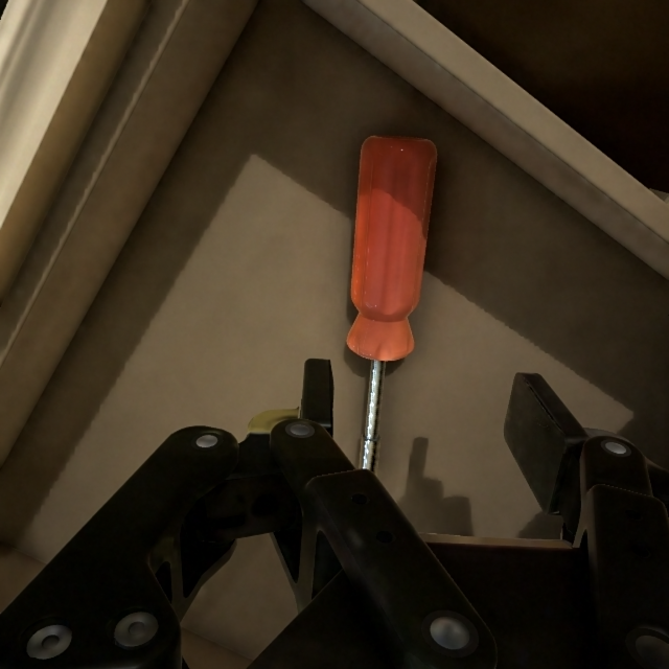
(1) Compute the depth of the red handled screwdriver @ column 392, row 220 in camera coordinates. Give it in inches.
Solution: 9.1
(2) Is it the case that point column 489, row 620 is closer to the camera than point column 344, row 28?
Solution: Yep
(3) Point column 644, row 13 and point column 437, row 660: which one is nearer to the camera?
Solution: point column 437, row 660
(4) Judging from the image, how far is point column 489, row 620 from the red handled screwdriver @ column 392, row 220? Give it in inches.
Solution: 6.8
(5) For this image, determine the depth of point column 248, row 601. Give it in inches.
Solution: 13.5
